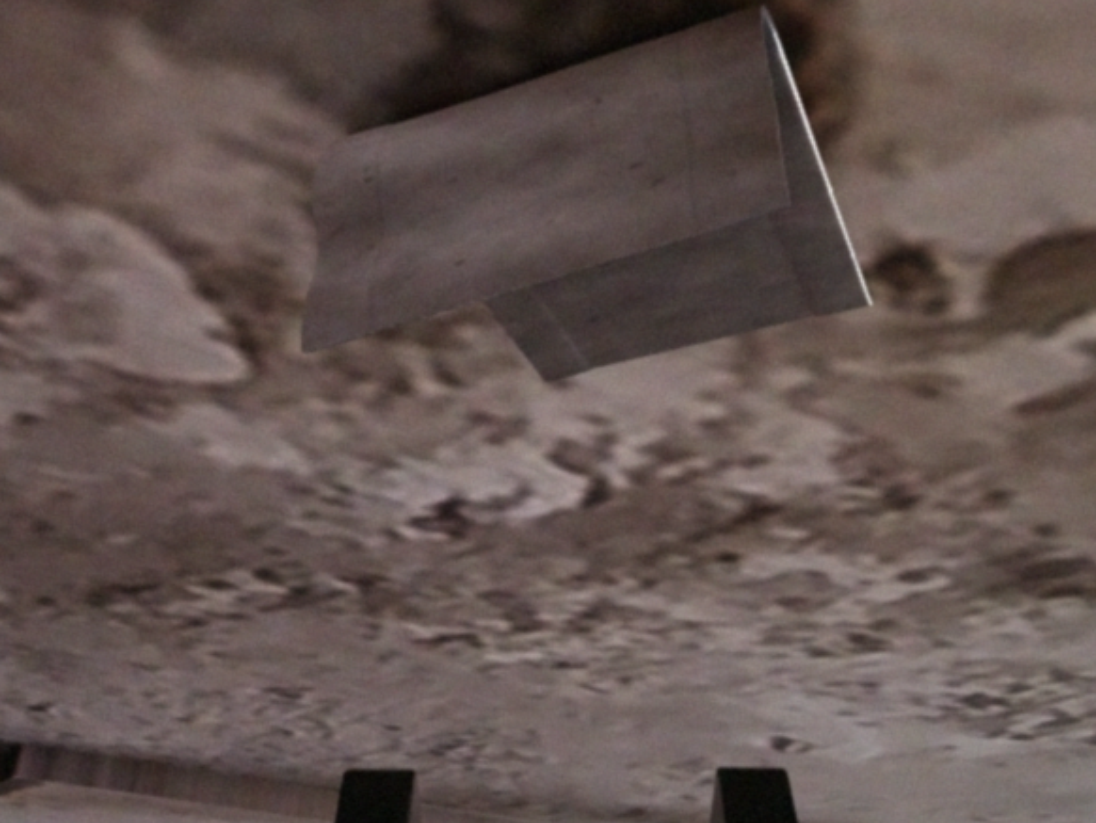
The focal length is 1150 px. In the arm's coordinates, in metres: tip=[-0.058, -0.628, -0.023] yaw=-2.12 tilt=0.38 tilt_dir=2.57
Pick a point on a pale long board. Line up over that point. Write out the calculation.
Pale long board: at (157, 814)
Going straight down, the gripper lands at: (566, 233)
Offset right in the picture ≈ -0.147 m
Offset up in the picture ≈ -0.343 m
Picture right, in the arm's axes = (cos(yaw), sin(yaw)) = (cos(-2.12), sin(-2.12)) = (-0.522, -0.853)
Picture up, in the arm's axes = (-sin(yaw), cos(yaw)) = (0.853, -0.522)
Move = offset right × picture right + offset up × picture up = -0.147 × (-0.522, -0.853) + (-0.343) × (0.853, -0.522) = (-0.216, 0.304) m
Target = tip + move = (-0.058, -0.628) + (-0.216, 0.304) = (-0.274, -0.324) m
Length of the move = √((-0.216)² + 0.304²) = 0.373 m
Lined up before moving (within 0.02 m)? 0.373 ≥ 0.02, so no
